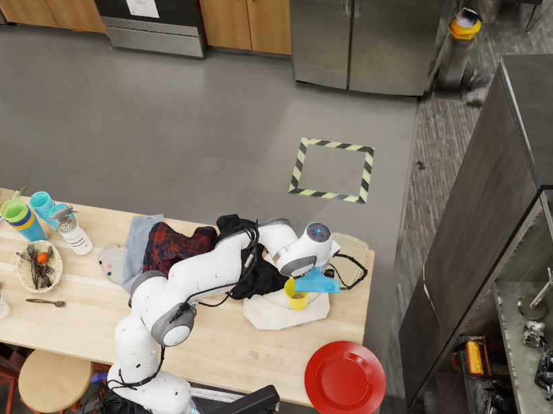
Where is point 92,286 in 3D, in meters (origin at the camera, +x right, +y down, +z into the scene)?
(-0.689, 0.297, 2.033)

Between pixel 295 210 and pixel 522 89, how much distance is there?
2.150m

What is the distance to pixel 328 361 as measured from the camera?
1806 millimetres

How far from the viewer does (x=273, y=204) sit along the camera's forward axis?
335.6 cm

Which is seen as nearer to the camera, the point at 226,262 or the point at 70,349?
the point at 226,262

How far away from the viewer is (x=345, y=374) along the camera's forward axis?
1783 millimetres

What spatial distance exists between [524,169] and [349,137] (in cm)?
246.4

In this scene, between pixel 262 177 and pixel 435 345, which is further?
pixel 262 177

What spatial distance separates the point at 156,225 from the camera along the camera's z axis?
1967mm

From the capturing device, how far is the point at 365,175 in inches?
135.50

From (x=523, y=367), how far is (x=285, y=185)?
2.292 meters

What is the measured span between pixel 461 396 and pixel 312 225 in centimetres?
96.9

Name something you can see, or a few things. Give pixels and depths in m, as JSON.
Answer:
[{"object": "red plate", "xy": [332, 371], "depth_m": 1.790}]

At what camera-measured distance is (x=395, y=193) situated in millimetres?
3353

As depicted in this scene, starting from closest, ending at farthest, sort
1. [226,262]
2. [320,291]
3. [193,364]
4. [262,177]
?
[226,262] < [320,291] < [193,364] < [262,177]

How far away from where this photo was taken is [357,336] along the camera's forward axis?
6.091ft

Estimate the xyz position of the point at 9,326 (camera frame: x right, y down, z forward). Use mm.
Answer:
(-968, 435, 1965)

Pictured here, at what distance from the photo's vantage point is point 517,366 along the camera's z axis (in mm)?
1259
